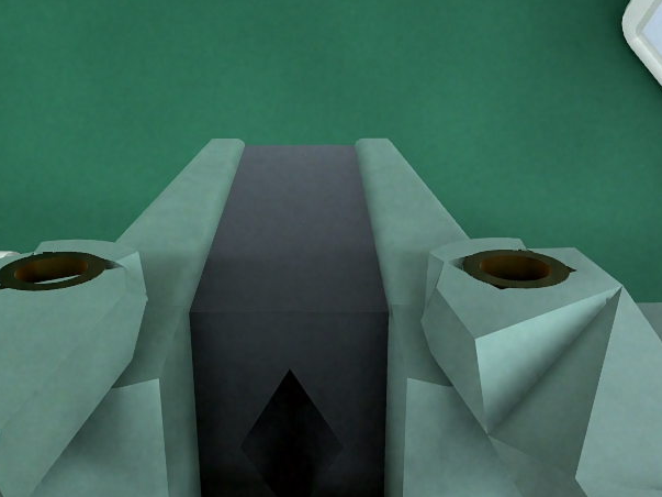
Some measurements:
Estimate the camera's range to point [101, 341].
That's 4.1 cm.
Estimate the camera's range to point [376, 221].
That's 7.3 cm.
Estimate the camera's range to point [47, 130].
That's 24.6 cm.
